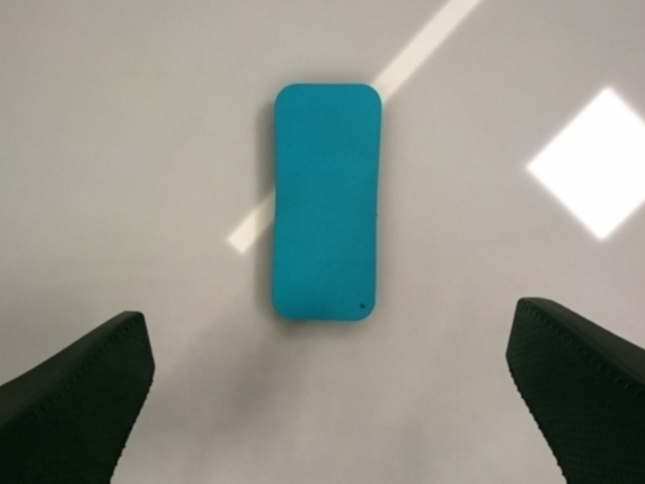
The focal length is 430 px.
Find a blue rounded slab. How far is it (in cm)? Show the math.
Position in the image: (310, 156)
Edges: (325, 320), (328, 83)
Apparent span = √((328 - 325)² + (320 - 83)²) = 237 px
Physical span ≈ 10.8 cm
Depth = focal length × physical span / apparent span = 430 × 10.8 / 237 = 19.6 cm
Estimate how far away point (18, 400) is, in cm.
7.7
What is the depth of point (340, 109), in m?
0.194
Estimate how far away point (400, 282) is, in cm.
21.6
